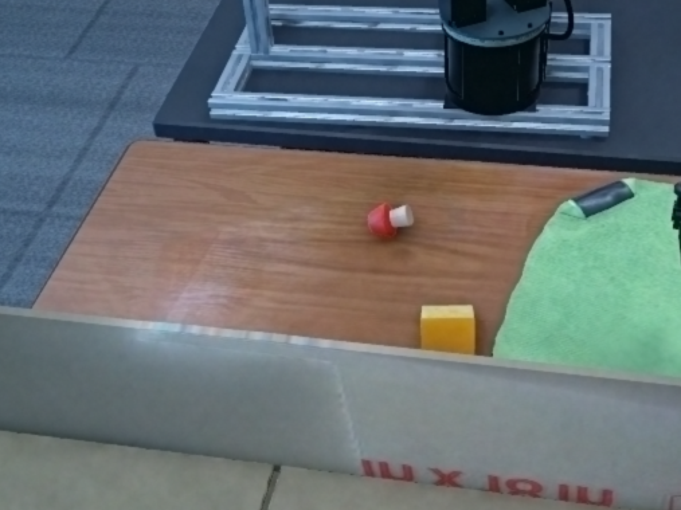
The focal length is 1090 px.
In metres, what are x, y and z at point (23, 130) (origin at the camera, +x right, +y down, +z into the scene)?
(-0.633, -0.248, 2.212)

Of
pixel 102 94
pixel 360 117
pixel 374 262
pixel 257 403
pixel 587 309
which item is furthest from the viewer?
pixel 102 94

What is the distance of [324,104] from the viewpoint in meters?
1.038

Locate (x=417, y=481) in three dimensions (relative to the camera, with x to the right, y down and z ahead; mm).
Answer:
(46, 135, 647)

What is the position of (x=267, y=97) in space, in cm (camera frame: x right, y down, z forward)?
(-7.0, -15.2, 105.6)

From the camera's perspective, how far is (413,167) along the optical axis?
0.909 meters

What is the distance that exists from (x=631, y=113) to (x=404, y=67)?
0.230m

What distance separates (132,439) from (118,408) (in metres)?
0.038

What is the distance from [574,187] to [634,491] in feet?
1.084

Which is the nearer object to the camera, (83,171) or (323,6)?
(323,6)

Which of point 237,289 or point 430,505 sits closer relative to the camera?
point 430,505

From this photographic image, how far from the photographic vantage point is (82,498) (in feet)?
2.157

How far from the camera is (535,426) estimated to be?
569mm

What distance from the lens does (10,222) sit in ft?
6.571

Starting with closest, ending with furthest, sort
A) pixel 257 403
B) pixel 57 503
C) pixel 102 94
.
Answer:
pixel 257 403, pixel 57 503, pixel 102 94

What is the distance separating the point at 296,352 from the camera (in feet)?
1.830

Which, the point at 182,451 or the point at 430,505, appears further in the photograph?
the point at 182,451

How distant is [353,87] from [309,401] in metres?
0.555

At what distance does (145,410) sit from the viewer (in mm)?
642

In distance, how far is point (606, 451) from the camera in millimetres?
575

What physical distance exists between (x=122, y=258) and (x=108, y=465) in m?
0.219

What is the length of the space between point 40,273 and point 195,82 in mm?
883

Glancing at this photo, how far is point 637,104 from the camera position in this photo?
3.407 ft
